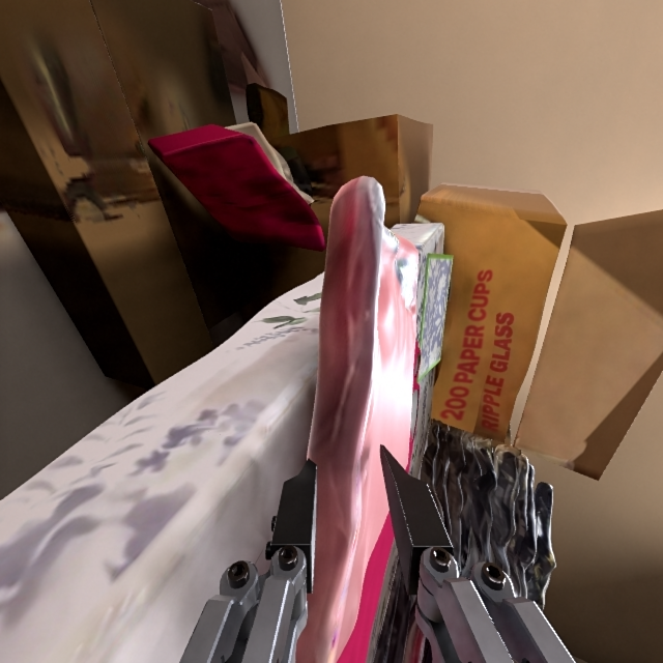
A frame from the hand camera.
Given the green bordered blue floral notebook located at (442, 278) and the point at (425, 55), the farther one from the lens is the point at (425, 55).
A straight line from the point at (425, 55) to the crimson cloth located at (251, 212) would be 39 inches long.
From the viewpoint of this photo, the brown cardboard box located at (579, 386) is 22 inches away.
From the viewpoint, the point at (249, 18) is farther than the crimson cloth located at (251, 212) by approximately 20 inches.
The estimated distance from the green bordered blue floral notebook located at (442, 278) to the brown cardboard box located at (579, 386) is 13 inches.
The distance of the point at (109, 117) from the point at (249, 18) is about 33 inches.
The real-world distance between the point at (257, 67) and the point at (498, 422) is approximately 52 inches.
